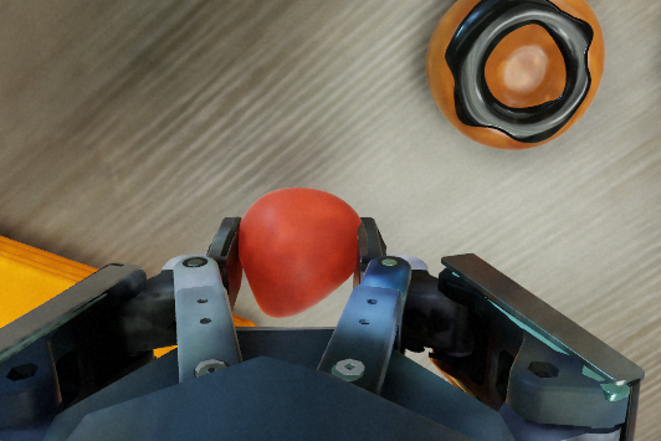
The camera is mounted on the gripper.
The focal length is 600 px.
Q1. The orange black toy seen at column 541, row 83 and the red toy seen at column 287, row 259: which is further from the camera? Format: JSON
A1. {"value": "orange black toy"}

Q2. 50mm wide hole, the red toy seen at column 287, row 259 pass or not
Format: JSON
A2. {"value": true}

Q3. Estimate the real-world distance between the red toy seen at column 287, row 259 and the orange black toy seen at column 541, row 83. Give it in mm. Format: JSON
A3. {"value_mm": 109}

